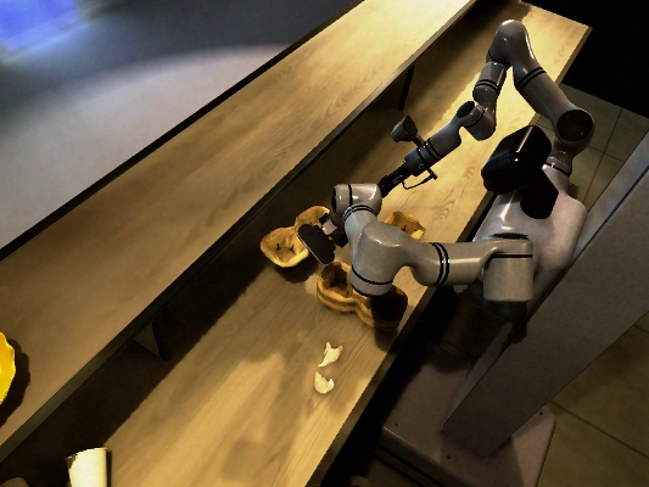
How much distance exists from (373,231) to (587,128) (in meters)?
0.646

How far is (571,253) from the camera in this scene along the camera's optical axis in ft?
3.328

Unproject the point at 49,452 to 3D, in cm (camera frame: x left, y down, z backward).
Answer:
(54.3, 41.2, -103.3)

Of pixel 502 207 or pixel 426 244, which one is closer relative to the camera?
pixel 426 244

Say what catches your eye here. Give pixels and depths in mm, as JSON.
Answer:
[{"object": "white paper cup", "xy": [83, 472], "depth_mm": 961}]

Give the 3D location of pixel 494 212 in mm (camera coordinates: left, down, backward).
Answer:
(-346, -63, -1059)

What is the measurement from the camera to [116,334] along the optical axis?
0.890 metres

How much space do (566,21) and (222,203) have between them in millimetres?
2185

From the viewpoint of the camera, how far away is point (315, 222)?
1349mm

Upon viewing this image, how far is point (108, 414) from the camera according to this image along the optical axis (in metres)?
1.092

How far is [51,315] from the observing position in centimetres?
89.6

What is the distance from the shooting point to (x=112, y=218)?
1.043m

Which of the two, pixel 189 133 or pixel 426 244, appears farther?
pixel 189 133

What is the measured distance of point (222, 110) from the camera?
129.8 centimetres

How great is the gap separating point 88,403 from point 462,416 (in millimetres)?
1005

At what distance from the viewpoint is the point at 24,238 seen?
98.8cm

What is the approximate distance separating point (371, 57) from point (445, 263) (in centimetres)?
93.4
